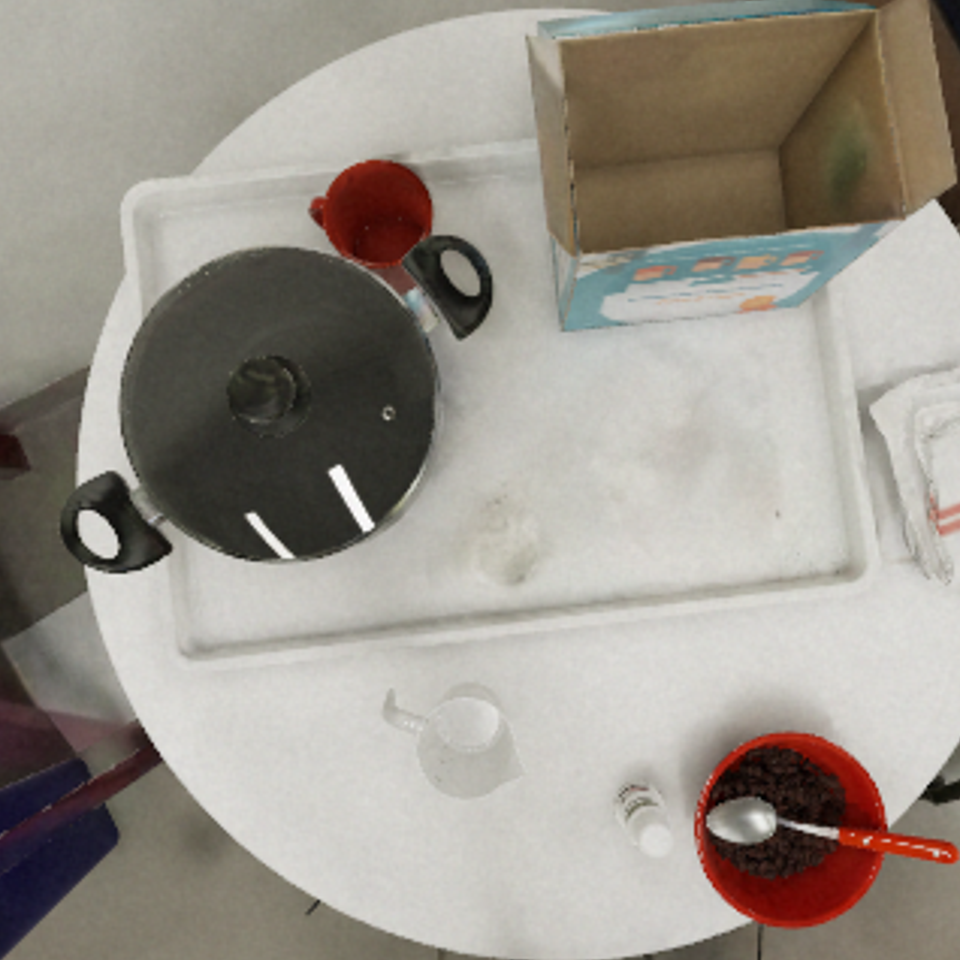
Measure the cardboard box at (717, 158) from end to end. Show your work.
True span ≈ 27.5 cm
Opposite edges: (540, 177), (947, 135)
Apparent span = √((947 − 540)² + (177 − 135)²) = 409 px
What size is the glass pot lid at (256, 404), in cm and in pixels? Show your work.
True span ≈ 24.5 cm
Opposite edges: (117, 404), (440, 404)
Apparent span = 440 − 117 = 323 px
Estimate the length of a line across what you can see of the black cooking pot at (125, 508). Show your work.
True span ≈ 8.0 cm
Opposite edges: (79, 486), (144, 570)
Apparent span = √((144 − 79)² + (570 − 486)²) = 106 px
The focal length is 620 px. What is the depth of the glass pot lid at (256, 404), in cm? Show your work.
Distance = focal length × true span ÷ apparent span = 620 × 24.5 ÷ 323 = 47.0 cm
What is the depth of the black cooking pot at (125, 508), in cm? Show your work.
Distance = focal length × true span ÷ apparent span = 620 × 8.0 ÷ 106 = 46.8 cm
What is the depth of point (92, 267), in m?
0.99
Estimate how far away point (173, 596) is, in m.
0.56
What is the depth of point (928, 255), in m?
0.61
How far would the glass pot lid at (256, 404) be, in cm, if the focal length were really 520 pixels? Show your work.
Distance = focal length × true span ÷ apparent span = 520 × 24.5 ÷ 323 = 39.4 cm
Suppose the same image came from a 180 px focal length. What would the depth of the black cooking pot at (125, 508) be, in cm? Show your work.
Distance = focal length × true span ÷ apparent span = 180 × 8.0 ÷ 106 = 13.6 cm
